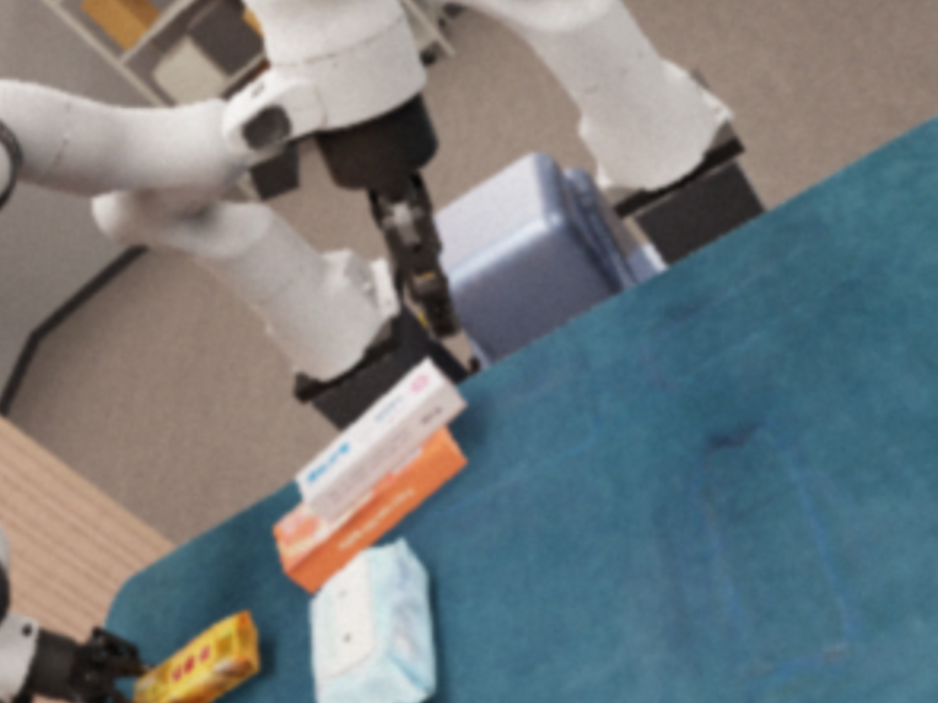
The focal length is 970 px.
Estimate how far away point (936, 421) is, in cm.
64.5
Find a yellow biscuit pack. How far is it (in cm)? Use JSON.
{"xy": [205, 656], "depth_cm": 103.0}
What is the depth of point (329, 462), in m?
1.03
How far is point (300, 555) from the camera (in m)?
1.04
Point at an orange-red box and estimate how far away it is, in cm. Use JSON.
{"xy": [310, 548], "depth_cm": 103.5}
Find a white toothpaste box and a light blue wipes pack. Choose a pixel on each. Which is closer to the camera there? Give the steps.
White toothpaste box: at (414, 421), depth ≈ 99.0 cm
Light blue wipes pack: at (373, 631), depth ≈ 84.0 cm
Comparison: 84.0 < 99.0
Answer: light blue wipes pack
